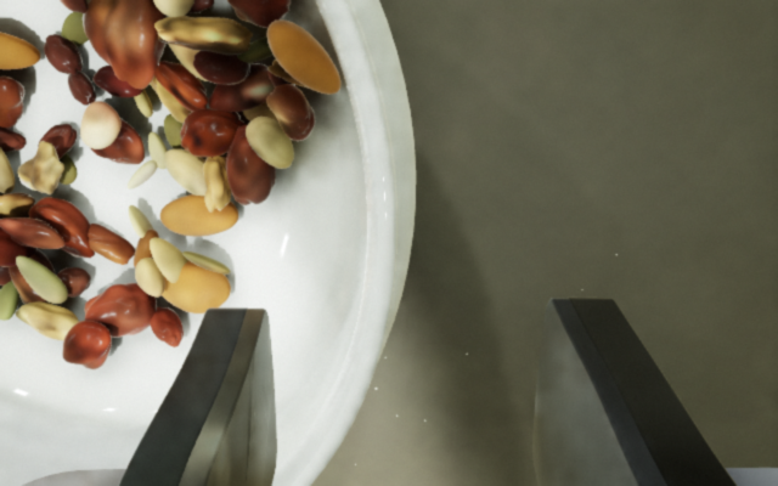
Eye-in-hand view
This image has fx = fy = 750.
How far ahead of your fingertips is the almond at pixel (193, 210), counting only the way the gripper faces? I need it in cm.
Roughly 8.5 cm

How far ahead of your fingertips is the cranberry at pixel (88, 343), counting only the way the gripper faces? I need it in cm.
Roughly 8.1 cm

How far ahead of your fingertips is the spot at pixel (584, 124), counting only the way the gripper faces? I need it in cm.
Roughly 8.7 cm

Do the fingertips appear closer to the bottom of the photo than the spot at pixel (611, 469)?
No

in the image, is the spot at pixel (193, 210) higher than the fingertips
Yes

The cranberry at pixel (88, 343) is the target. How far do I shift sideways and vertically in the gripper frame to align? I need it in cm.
7.4 cm to the left, 3.6 cm down

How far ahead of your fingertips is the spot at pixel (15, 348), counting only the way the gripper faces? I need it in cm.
Roughly 9.2 cm

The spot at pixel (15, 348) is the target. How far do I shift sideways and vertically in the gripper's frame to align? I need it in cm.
9.7 cm to the left, 4.3 cm down

